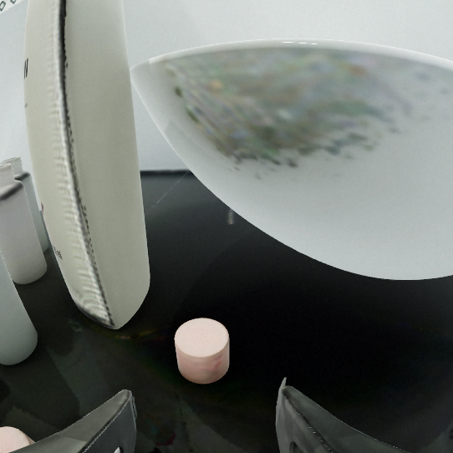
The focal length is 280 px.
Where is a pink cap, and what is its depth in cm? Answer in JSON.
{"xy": [205, 355], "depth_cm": 10.4}
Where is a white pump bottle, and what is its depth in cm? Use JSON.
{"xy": [98, 247], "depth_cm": 11.9}
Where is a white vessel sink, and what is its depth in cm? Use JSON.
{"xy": [435, 160], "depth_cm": 6.3}
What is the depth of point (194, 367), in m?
0.107
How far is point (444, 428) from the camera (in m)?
0.071
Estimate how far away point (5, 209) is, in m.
0.151
